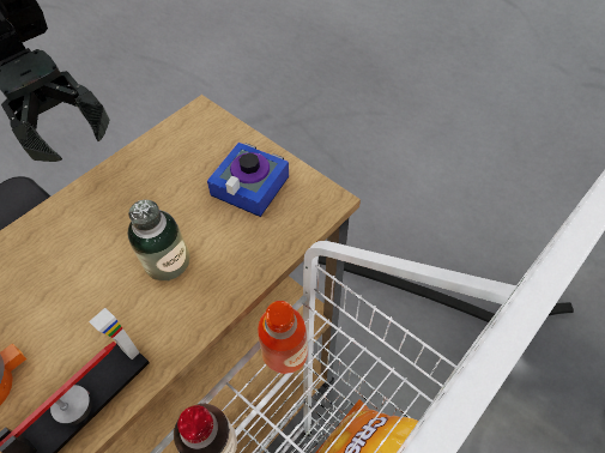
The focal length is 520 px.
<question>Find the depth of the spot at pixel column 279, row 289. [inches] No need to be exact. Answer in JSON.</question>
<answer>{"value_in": 48}</answer>
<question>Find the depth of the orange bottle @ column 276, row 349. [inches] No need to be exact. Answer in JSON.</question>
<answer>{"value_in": 27}</answer>
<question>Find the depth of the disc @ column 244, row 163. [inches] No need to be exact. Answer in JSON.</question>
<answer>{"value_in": 32}</answer>
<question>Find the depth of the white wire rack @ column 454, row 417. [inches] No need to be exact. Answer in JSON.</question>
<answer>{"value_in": 8}</answer>
